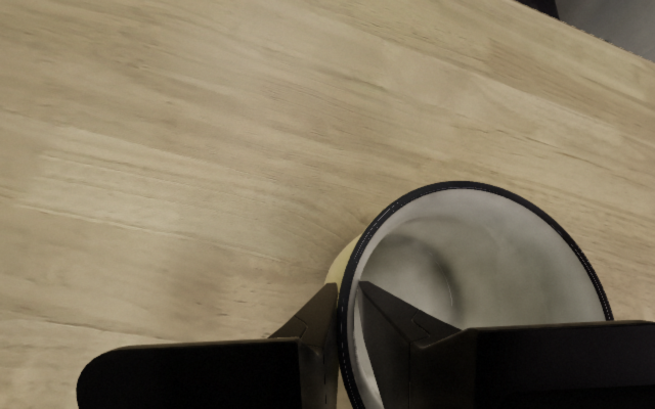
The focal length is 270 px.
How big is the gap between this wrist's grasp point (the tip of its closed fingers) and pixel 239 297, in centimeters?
7.7

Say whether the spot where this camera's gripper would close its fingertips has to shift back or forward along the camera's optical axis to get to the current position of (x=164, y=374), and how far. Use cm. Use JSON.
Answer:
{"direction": "back", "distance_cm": 7.3}

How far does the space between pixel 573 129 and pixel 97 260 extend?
15.49 inches

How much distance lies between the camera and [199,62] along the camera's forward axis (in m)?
0.189

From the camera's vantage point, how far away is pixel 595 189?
249 millimetres

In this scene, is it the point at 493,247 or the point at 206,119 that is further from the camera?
the point at 206,119

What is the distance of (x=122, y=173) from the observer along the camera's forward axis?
159mm

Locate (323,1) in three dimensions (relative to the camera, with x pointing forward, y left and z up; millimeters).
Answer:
(231, 3, 172)

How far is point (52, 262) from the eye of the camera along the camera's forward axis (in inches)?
5.52

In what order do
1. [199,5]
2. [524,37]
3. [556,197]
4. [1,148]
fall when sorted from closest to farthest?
[1,148] < [199,5] < [556,197] < [524,37]

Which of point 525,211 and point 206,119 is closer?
point 525,211

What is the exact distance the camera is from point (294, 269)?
168mm

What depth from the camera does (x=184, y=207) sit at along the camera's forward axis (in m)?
0.162

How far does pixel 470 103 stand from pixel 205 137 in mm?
219

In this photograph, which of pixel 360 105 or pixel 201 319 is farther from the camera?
pixel 360 105

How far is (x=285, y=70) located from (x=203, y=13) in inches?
2.81

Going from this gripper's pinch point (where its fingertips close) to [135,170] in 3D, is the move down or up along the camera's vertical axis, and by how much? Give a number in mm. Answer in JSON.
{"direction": "up", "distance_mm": 57}

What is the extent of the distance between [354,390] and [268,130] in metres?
0.160

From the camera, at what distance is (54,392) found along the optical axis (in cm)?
12.8

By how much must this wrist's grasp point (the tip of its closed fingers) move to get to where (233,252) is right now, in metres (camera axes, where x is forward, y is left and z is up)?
(0.054, 0.063, 0.008)

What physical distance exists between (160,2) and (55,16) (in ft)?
0.206

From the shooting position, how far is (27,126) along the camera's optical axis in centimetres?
15.4

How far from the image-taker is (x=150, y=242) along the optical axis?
153mm

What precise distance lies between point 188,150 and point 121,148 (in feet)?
0.121

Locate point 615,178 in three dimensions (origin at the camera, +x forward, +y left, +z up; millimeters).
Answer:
(259, -275, 25)

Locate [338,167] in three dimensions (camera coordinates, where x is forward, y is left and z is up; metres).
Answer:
(0.193, -0.008, 0.027)

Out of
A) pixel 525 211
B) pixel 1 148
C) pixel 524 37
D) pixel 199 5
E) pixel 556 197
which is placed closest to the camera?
pixel 525 211
